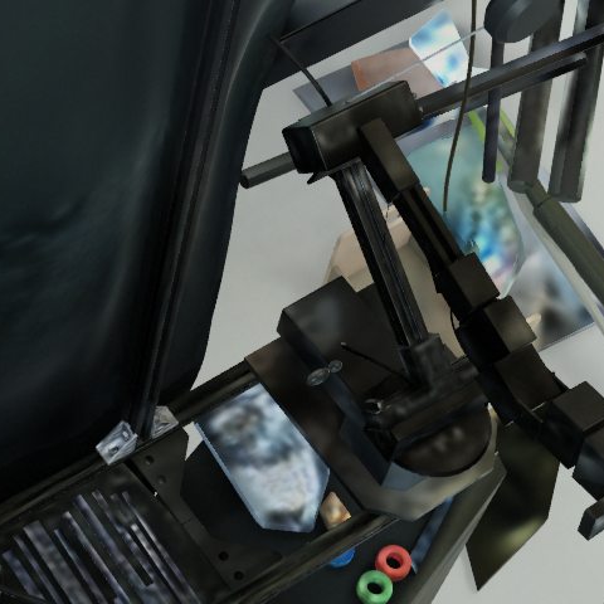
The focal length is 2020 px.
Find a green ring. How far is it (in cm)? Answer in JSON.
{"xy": [378, 599], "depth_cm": 188.7}
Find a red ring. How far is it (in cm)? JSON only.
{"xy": [404, 569], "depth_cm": 190.6}
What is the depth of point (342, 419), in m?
1.780
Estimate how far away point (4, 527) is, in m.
1.711
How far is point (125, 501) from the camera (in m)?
1.745
